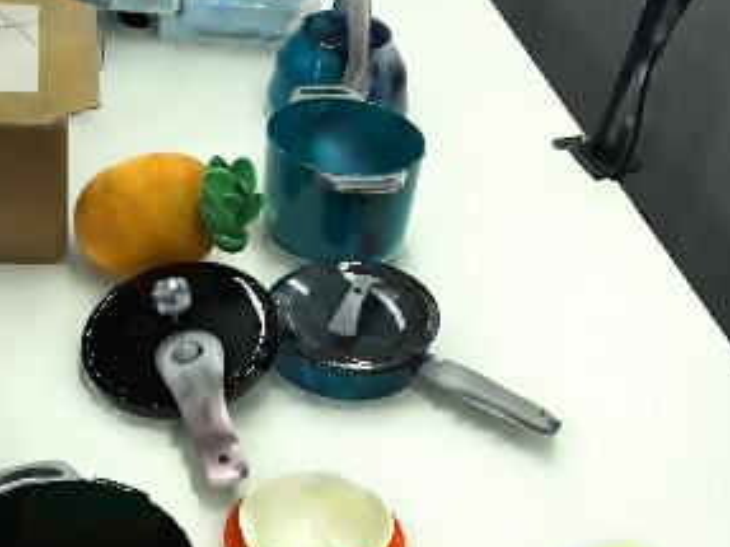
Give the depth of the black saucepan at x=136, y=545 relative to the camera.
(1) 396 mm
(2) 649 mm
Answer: 2
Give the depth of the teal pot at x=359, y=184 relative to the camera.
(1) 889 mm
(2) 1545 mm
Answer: 1
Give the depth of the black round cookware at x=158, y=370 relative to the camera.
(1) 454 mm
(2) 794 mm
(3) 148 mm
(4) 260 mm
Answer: 2
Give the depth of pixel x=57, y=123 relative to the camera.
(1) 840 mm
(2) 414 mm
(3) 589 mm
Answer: 1
